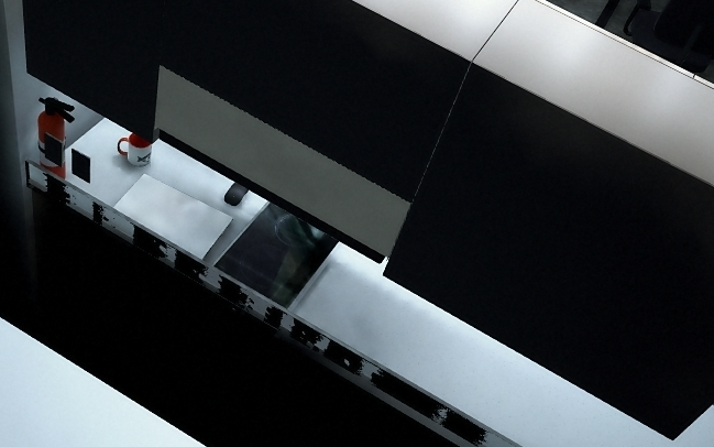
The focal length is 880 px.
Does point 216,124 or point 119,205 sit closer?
point 216,124

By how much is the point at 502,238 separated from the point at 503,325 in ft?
0.99

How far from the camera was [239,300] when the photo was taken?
280.8 centimetres

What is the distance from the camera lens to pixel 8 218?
326.7 cm

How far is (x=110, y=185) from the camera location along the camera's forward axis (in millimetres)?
3027

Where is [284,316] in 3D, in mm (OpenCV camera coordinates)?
(-230, 294, 2775)

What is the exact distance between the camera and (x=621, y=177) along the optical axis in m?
1.84

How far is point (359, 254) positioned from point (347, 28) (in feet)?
4.18

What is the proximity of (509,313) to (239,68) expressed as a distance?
3.033 ft

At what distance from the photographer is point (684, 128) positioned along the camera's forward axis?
186.2 cm

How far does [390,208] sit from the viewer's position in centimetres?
222.5

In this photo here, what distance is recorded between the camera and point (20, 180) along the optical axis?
3.05 metres

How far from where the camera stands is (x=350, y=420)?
299.1 centimetres

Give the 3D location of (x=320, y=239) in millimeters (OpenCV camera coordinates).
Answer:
(-128, 56, 3080)

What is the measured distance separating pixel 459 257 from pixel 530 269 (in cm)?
18.8

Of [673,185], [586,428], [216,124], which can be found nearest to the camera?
[673,185]

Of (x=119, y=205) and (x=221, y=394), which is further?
(x=221, y=394)
